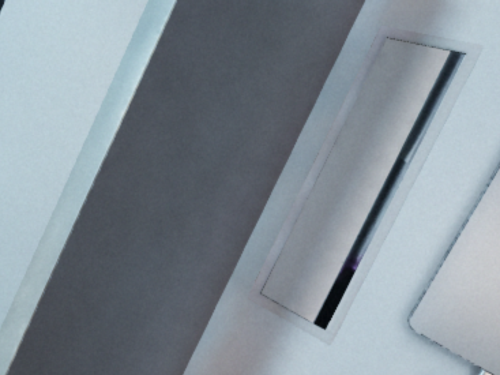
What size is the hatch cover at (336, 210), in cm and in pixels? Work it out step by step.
Physical span ≈ 36.7 cm
Edges: (287, 308), (419, 45)
Span in the image = √((419 - 287)² + (308 - 45)²) = 294 px
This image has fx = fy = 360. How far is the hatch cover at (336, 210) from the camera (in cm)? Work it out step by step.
Distance = focal length · physical span / span in the image = 360 · 36.7 / 294 = 44.9 cm
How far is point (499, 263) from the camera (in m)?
0.37
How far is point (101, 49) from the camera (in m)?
0.65
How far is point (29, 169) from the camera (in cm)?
68.2
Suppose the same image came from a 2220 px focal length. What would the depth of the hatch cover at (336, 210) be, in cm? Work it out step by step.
Distance = focal length · physical span / span in the image = 2220 · 36.7 / 294 = 277.1 cm
